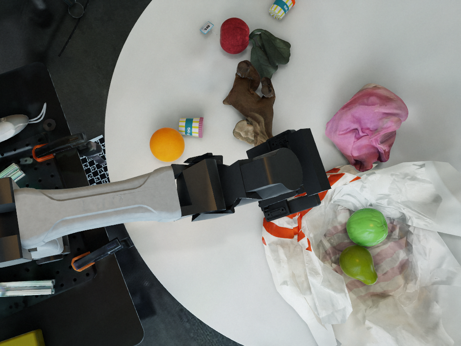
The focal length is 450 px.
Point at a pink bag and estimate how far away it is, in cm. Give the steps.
Location: (347, 129)
Endpoints: (343, 154), (400, 98)
Span in the image = √((400 − 343)² + (154 − 98)²) = 80 px
Actual span ≈ 16.4 cm
Distance from the camera = focal length × actual span / span in the image = 450 × 16.4 / 80 = 92.2 cm
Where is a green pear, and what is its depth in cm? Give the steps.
Location: (355, 263)
Endpoints: (340, 254), (375, 270)
Span in the image = √((375 − 340)² + (270 − 254)²) = 38 px
Actual span ≈ 7.6 cm
Distance from the camera = focal length × actual span / span in the image = 450 × 7.6 / 38 = 90.0 cm
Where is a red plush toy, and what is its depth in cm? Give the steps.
Location: (234, 41)
Endpoints: (225, 21), (278, 64)
Span in the image = √((278 − 225)² + (64 − 21)²) = 68 px
Actual span ≈ 14.7 cm
Distance from the camera = focal length × actual span / span in the image = 450 × 14.7 / 68 = 97.3 cm
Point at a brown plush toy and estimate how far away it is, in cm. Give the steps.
Location: (243, 88)
Endpoints: (246, 142), (251, 63)
Span in the image = √((251 − 246)² + (142 − 63)²) = 79 px
Actual span ≈ 16.7 cm
Distance from the camera = focal length × actual span / span in the image = 450 × 16.7 / 79 = 95.1 cm
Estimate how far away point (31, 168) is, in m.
0.881
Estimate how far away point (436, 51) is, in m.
1.063
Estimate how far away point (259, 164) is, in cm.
55.6
